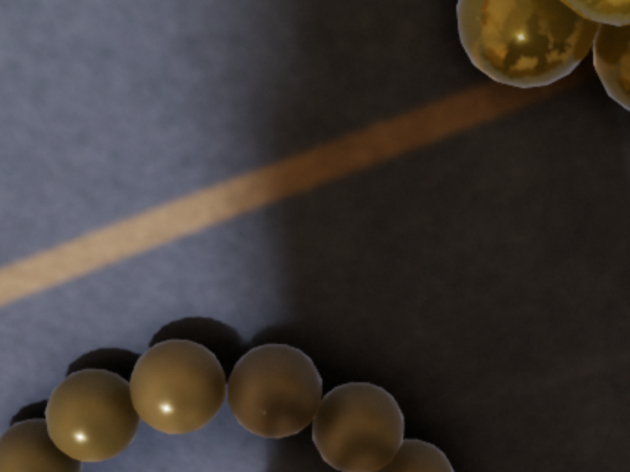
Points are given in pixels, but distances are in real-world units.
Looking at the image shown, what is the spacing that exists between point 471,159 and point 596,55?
0.017 metres

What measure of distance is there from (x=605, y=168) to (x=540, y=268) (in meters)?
0.012

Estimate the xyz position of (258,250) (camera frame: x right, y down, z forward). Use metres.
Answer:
(-0.005, 0.001, 0.110)

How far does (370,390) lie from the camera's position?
0.374ft

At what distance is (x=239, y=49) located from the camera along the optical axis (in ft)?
0.327

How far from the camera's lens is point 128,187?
4.21 inches

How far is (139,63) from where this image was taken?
10.1cm

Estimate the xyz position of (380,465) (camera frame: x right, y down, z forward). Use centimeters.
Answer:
(0.7, 2.3, 11.3)

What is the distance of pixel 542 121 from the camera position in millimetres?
102

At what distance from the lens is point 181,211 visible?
108mm

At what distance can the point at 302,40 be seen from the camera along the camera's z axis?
99mm

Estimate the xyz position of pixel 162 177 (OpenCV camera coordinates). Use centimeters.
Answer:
(-1.4, -0.5, 10.6)

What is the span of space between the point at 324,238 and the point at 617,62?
33mm

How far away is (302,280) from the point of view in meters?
0.112

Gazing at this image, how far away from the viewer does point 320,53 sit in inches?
3.92
